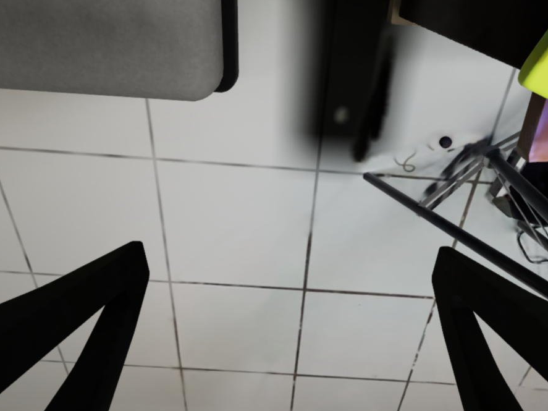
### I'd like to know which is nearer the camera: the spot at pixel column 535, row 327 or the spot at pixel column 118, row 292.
the spot at pixel column 535, row 327

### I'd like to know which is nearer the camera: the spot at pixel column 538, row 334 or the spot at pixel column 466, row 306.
the spot at pixel column 538, row 334

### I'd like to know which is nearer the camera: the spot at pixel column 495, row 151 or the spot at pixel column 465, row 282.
the spot at pixel column 465, row 282

